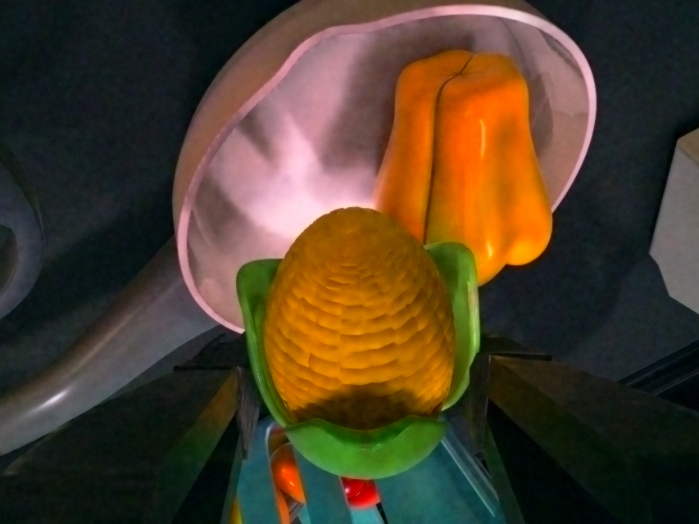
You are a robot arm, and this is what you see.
What is the true 3D distance from the yellow orange toy food @ (485, 187) to the surface at (537, 276)?
A: 16.1 centimetres
B: 28.3 centimetres
Answer: A
whats closer to the camera the surface at (590, 124) or the surface at (537, 276)
A: the surface at (590, 124)
B: the surface at (537, 276)
Answer: A
What distance separates the yellow orange toy food @ (485, 187) from the camera?
A: 7.4 centimetres
B: 14.7 centimetres
Answer: B
Find the real distance, not the image one, between the surface at (590, 124) and the surface at (96, 168).
A: 21.2 centimetres
B: 34.8 centimetres
C: 12.9 centimetres
Answer: C
what depth is the surface at (96, 168) at
A: 1.5 centimetres
B: 7.0 centimetres
C: 15.1 centimetres
D: 3.2 centimetres
Answer: C
Now find how far the surface at (580, 373) is from the surface at (263, 412).
A: 4.5 centimetres
B: 9.8 centimetres
C: 21.2 centimetres
Answer: C
In this picture, how far from the camera is the surface at (263, 412)?
A: 47.7 centimetres
B: 18.5 centimetres
C: 29.7 centimetres
D: 11.5 centimetres
Answer: C
